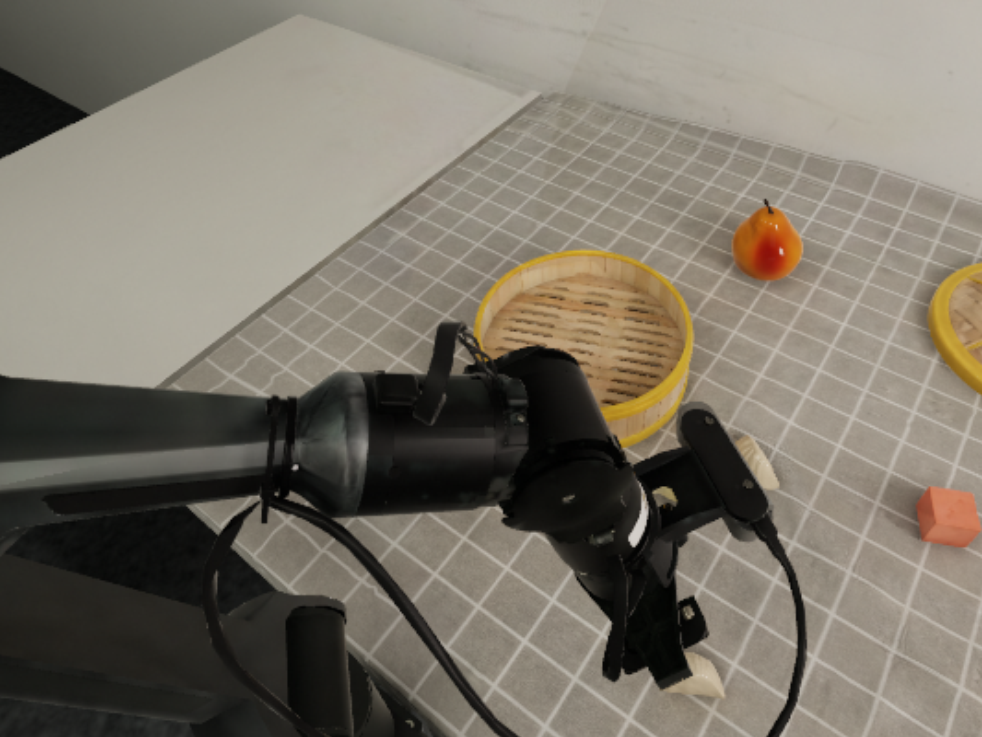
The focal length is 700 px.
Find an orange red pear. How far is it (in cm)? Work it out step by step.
Pixel: (776, 244)
Edges: (742, 222), (792, 271)
Apparent span = sqrt((792 - 742)^2 + (271 - 222)^2) = 70 px
Physical span ≈ 8.0 cm
Depth = focal length * physical span / apparent span = 700 * 8.0 / 70 = 80.0 cm
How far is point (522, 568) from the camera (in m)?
0.592
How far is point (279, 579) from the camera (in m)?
0.595
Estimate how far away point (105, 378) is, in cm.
76.1
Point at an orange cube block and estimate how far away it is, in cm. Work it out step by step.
Pixel: (949, 511)
Edges: (944, 544), (953, 490)
Apparent span = sqrt((953 - 944)^2 + (544 - 490)^2) = 55 px
Physical span ≈ 4.7 cm
Depth = focal length * physical span / apparent span = 700 * 4.7 / 55 = 59.8 cm
